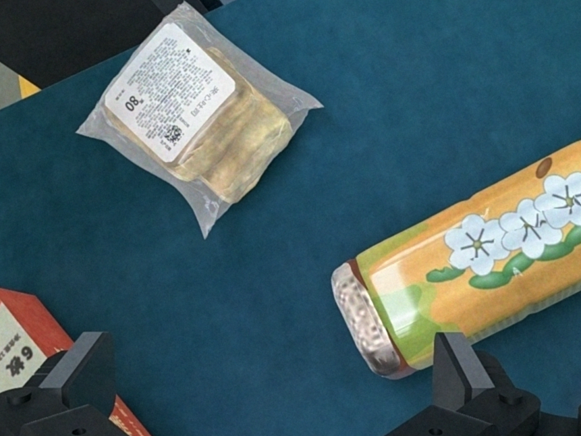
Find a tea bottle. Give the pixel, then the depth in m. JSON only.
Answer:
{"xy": [536, 225], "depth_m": 0.336}

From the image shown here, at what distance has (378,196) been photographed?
1.408 ft

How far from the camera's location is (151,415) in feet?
1.436

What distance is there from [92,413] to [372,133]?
12.97 inches

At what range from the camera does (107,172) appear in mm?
493

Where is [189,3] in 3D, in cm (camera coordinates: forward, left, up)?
(75.9, 10.4, 22.1)

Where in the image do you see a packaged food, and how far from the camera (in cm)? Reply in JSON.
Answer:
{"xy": [185, 130], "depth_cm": 42.3}

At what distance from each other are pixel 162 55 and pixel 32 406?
324 mm

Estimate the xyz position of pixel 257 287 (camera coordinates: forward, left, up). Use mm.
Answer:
(438, 20, -41)

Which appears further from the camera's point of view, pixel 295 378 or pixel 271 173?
pixel 271 173

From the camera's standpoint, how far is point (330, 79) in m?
0.459

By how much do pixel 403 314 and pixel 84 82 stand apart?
11.78 inches

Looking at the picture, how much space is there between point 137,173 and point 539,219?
264mm

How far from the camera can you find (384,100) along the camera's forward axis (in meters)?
0.444

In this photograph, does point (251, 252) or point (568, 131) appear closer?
point (568, 131)

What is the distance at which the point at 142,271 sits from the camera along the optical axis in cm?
46.5

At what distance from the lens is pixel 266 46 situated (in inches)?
18.89

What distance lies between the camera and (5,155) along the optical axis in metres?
0.524

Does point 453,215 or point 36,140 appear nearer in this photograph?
point 453,215
